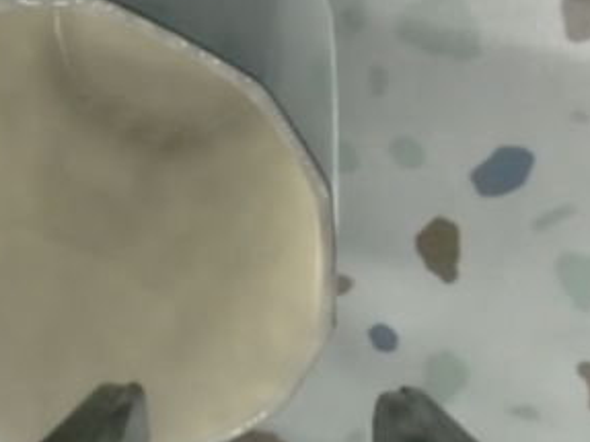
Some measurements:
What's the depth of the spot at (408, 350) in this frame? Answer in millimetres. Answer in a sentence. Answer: The spot at (408, 350) sits about 319 mm away.
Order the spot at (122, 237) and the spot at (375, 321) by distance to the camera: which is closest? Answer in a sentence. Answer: It's the spot at (122, 237).
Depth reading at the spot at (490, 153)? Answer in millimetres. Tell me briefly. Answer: Roughly 289 mm from the viewpoint.
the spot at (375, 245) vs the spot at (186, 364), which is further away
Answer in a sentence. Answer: The spot at (375, 245) is the farther one.
